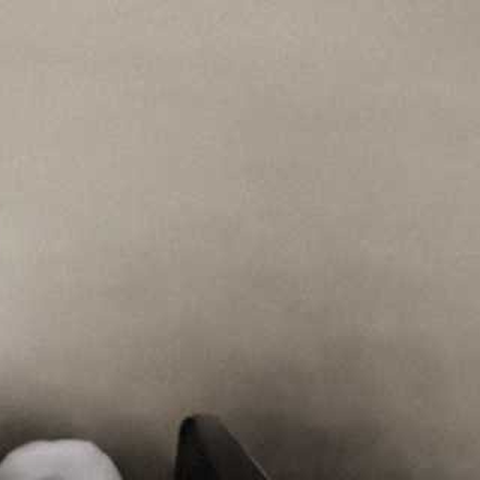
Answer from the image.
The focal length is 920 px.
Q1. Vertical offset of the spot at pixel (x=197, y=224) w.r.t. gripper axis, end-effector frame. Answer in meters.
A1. Up by 0.018 m

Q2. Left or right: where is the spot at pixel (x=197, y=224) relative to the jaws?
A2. Right

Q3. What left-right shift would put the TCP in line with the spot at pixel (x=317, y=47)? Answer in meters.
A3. Right by 0.047 m

